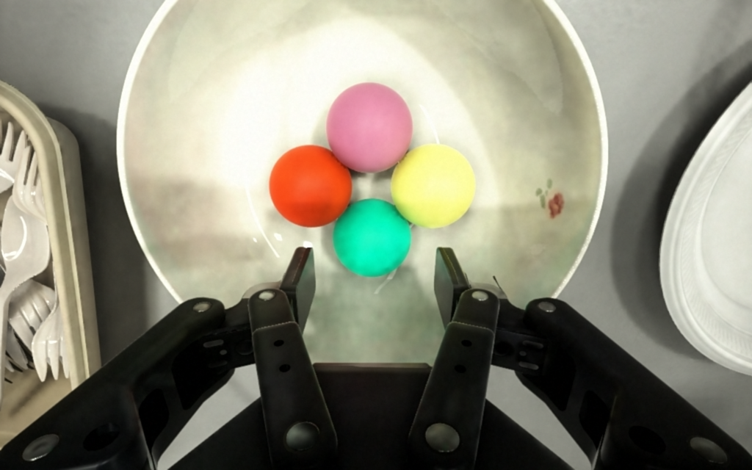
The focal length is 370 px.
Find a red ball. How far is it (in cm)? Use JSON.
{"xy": [303, 181], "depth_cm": 16.1}
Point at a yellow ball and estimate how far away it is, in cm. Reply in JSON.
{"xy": [439, 193], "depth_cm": 16.0}
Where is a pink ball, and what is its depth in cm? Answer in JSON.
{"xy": [361, 117], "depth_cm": 15.1}
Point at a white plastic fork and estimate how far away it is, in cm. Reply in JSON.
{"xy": [13, 349], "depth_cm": 22.4}
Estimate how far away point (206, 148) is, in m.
0.17
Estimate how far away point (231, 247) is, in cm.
18.5
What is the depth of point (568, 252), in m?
0.15
